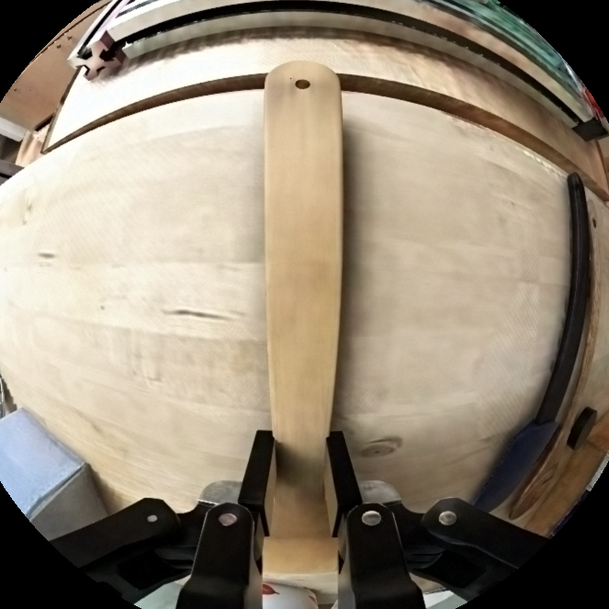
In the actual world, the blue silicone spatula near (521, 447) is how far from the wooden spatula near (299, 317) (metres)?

0.188 metres

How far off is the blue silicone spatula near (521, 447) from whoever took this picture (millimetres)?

103 millimetres

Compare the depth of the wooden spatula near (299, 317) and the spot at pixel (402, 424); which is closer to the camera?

the wooden spatula near (299, 317)

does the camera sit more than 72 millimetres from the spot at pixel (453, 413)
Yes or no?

yes

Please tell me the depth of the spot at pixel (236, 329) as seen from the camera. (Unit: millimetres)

100 millimetres

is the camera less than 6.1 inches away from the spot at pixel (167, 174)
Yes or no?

yes

